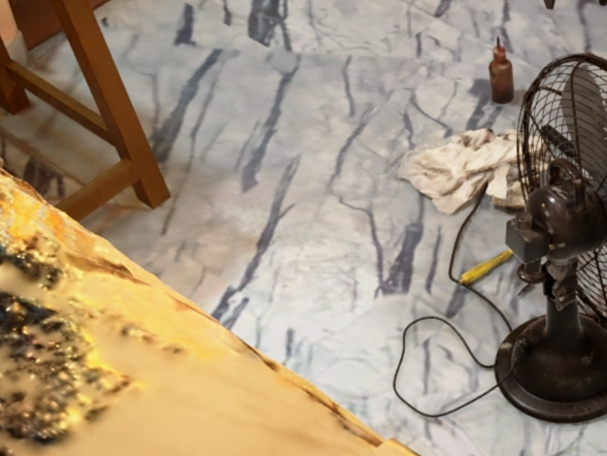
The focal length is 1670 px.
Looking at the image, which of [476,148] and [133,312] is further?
[476,148]

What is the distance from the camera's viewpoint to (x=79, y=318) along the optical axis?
6.696 feet

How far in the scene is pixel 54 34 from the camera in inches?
142.02

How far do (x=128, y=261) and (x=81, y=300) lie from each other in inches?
4.14

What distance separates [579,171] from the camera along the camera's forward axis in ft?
7.912

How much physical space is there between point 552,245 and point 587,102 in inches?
8.71

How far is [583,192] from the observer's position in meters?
2.411

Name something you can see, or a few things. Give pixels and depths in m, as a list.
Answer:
- black table fan (550, 348): 2.654 m
- brown bottle (499, 86): 3.190 m
- white rag (460, 167): 3.068 m

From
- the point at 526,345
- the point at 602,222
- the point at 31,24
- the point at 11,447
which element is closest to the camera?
the point at 11,447

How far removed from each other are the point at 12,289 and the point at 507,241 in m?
0.770

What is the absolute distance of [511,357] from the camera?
2733 millimetres

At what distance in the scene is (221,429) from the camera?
6.162 feet

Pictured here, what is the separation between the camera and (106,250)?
214.6cm

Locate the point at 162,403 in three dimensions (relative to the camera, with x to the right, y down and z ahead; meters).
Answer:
(-0.162, 0.201, 1.918)

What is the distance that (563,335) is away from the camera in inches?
103.62

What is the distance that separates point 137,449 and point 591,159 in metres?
0.964

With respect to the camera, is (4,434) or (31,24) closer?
(4,434)

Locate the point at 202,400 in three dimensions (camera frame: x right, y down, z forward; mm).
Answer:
(-115, 197, 1912)
